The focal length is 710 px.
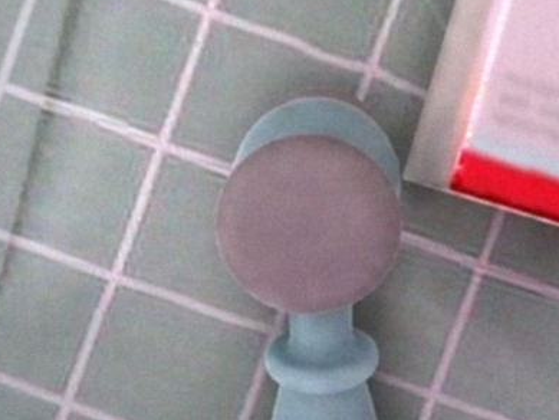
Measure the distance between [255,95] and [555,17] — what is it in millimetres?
101

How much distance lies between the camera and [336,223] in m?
0.122

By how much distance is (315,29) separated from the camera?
0.194m

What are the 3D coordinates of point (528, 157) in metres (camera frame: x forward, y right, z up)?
(0.111, 0.040, 0.009)

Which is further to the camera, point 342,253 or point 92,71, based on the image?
point 92,71

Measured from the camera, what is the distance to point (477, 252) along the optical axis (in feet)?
0.632

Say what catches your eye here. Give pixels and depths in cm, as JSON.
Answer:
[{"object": "light blue handled toy", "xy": [309, 253], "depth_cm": 12.4}]

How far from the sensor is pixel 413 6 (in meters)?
0.191

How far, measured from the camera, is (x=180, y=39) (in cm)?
19.8

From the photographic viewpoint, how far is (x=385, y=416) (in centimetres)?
19.8

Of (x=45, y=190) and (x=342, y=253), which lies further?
(x=45, y=190)

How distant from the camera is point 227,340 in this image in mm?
201

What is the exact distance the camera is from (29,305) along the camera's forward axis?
8.10 inches

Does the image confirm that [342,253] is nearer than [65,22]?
Yes

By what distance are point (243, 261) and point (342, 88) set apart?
0.084 m

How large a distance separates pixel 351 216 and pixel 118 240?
0.099 metres

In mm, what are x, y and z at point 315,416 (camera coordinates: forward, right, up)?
(164, 8, -47)
